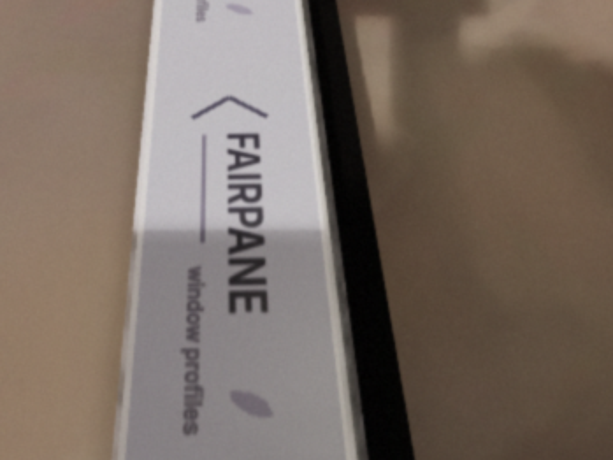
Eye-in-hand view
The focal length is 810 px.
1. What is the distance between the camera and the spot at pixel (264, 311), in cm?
Around 13 cm.
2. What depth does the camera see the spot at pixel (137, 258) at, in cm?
That's 13 cm.
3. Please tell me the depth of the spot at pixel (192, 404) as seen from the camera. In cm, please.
12 cm.
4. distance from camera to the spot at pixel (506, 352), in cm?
Close to 20 cm.
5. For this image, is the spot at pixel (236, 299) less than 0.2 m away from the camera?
yes
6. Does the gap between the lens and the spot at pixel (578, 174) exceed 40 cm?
no
